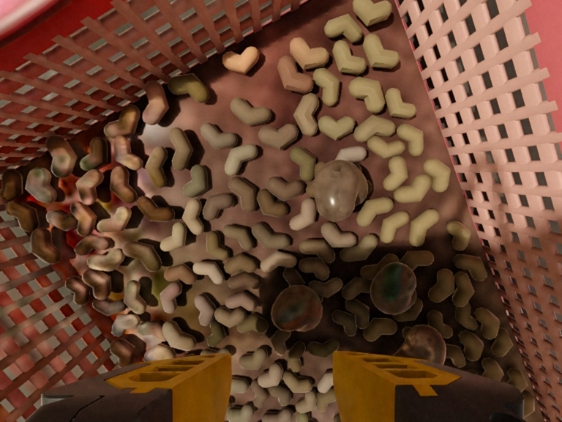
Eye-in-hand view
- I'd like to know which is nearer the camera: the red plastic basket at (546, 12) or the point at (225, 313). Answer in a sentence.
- Of the red plastic basket at (546, 12) and the point at (225, 313), the camera is closer to the red plastic basket at (546, 12).
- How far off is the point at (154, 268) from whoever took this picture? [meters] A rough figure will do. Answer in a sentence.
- The camera's distance to the point at (154, 268) comes out to 0.15 m.
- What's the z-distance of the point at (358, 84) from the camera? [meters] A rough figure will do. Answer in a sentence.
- The range from the camera to the point at (358, 84) is 0.12 m.
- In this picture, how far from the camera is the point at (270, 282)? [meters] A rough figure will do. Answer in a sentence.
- The camera sees the point at (270, 282) at a depth of 0.16 m.
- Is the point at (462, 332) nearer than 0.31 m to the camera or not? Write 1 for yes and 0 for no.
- 1
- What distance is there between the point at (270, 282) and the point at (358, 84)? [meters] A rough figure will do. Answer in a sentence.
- The direct distance between the point at (270, 282) and the point at (358, 84) works out to 0.11 m.
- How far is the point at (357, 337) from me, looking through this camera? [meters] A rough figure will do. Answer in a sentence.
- The z-distance from the camera to the point at (357, 337) is 0.17 m.
